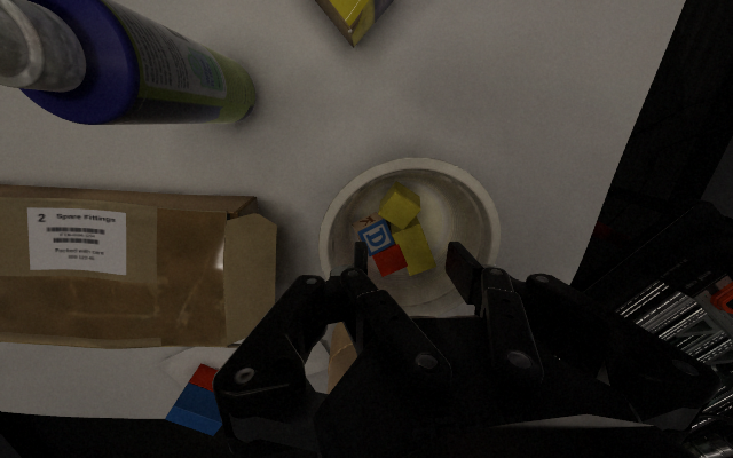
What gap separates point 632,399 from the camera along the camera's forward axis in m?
0.07

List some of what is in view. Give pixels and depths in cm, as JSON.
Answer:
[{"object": "long yellow block", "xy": [419, 263], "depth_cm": 25.8}, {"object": "small red block", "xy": [392, 258], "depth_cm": 25.3}, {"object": "letter block", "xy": [370, 224], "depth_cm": 24.1}, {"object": "whiteboard spray bottle", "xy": [201, 87], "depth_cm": 14.9}, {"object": "yellow cube block", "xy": [399, 198], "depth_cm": 22.6}, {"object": "long blue block", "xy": [207, 418], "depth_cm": 30.1}]

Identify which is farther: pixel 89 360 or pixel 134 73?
pixel 89 360

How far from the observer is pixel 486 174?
26.2 cm

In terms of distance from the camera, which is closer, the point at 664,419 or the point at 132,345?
the point at 664,419

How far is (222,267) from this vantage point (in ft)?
0.72

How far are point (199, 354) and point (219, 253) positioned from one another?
0.20 m

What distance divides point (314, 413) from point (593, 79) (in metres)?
0.33

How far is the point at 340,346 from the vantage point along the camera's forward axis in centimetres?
28.4

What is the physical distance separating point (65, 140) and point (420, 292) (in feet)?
1.19

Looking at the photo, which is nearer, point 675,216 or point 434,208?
point 434,208

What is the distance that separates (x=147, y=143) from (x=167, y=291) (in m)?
0.14

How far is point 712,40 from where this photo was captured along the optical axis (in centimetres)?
89.2

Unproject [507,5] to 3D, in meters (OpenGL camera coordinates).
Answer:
(0.113, 0.179, -0.210)

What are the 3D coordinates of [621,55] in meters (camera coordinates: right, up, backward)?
(0.220, 0.150, -0.226)

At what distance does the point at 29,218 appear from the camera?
213mm

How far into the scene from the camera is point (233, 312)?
0.739ft

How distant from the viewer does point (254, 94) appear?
224 mm
